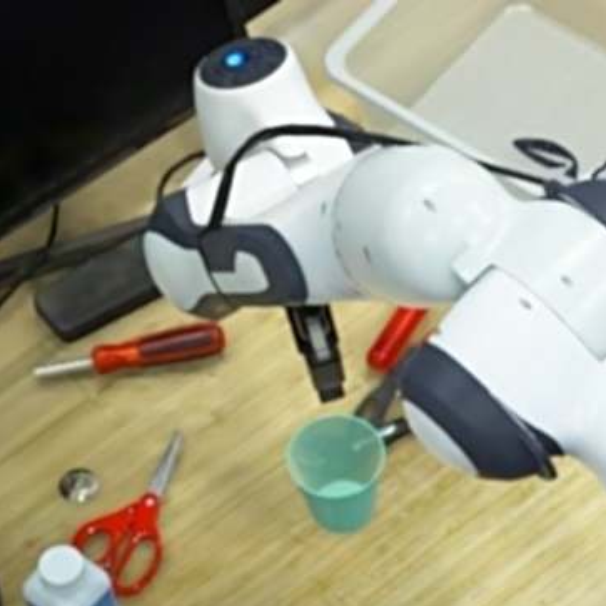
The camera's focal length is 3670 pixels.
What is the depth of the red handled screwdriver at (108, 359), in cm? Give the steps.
True size ≈ 16.3 cm
Opposite edges: (35, 374), (225, 336)
Size in pixels = sqrt((225 - 35)^2 + (374 - 336)^2) = 194 px
Depth = focal length * true size / size in pixels = 3670 * 16.3 / 194 = 308.4 cm
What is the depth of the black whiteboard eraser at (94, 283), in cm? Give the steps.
True size ≈ 5.7 cm
Opposite edges: (84, 263), (114, 321)
Size in pixels = sqrt((114 - 84)^2 + (321 - 263)^2) = 65 px
Depth = focal length * true size / size in pixels = 3670 * 5.7 / 65 = 321.8 cm
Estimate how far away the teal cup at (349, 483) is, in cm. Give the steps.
True size ≈ 9.5 cm
Opposite edges: (317, 419), (368, 520)
Size in pixels = sqrt((368 - 317)^2 + (520 - 419)^2) = 113 px
Depth = focal length * true size / size in pixels = 3670 * 9.5 / 113 = 308.5 cm
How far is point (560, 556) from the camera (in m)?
3.00
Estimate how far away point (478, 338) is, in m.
2.31
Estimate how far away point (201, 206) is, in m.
2.64
